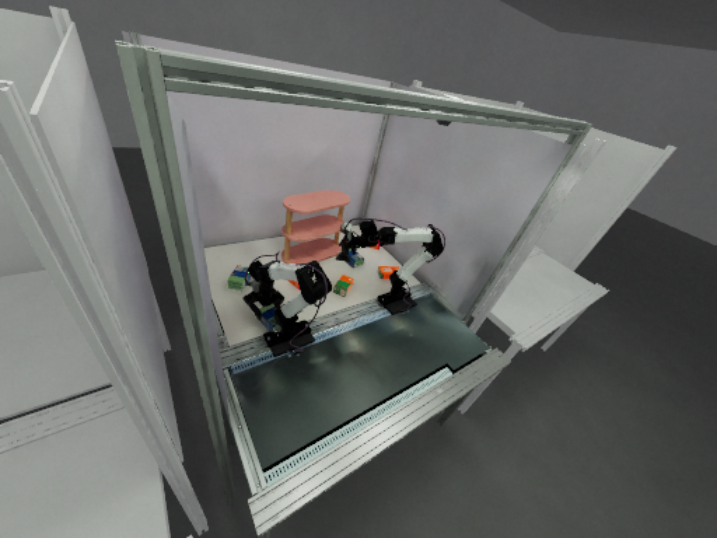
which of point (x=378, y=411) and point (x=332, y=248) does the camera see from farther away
point (x=332, y=248)
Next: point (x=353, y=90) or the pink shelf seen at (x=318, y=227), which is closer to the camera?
point (x=353, y=90)
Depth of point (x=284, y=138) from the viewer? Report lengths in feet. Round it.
5
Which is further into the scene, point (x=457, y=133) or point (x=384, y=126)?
point (x=384, y=126)
